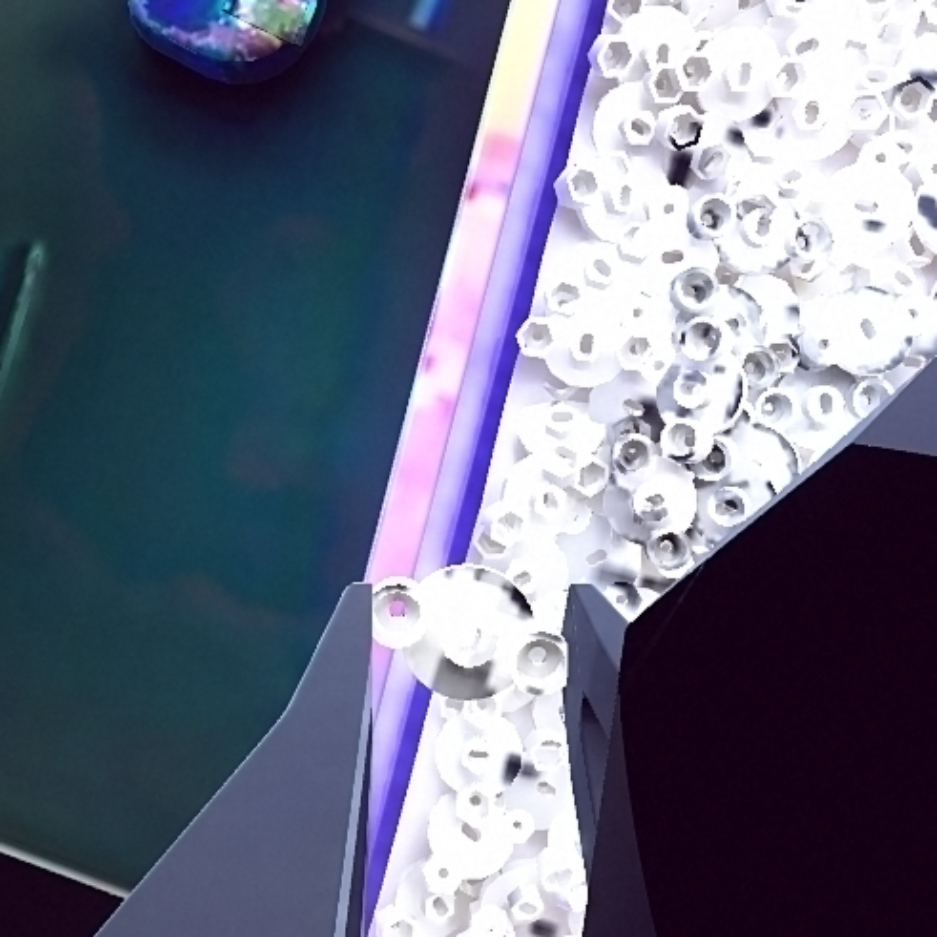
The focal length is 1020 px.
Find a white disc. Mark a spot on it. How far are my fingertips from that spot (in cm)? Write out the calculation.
Where the fingertips would meet: pixel (468, 616), depth ~ 13.7 cm
White disc: pixel (428, 600), depth ~ 13.8 cm
Forward = object depth - fingertip depth = 13.8 - 13.7 = 0.1 cm
Right of the fingertips ~ -0.5 cm
Down from the fingertips ~ -0.2 cm
Distance = sqrt(forward**2 + right**2 + down**2) = sqrt(0.1**2 + (-0.5)**2 + (-0.2)**2) = 0.5 cm
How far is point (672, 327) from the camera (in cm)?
20.9
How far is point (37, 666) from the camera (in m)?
0.24
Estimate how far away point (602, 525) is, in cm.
21.2
